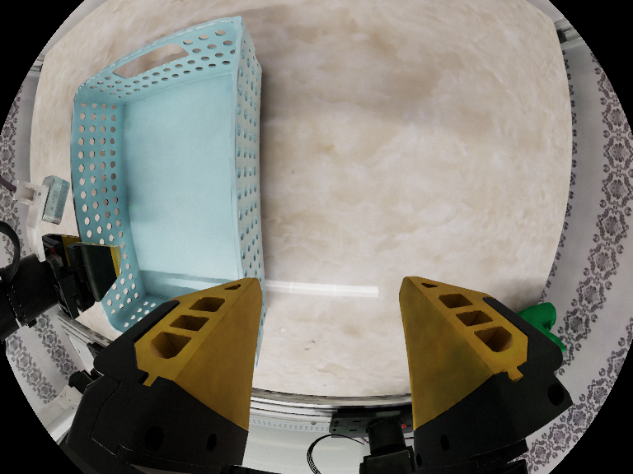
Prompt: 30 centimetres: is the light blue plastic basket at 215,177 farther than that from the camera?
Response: no

